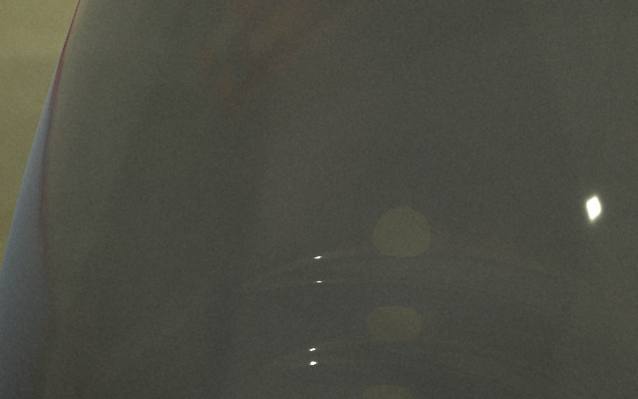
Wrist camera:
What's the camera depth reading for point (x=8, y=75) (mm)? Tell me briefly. About 94 millimetres.
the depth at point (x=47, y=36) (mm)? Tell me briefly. 91 millimetres, roughly.
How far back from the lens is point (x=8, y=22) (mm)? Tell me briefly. About 91 millimetres from the camera.
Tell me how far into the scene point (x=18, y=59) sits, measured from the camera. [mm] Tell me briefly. Roughly 93 millimetres.
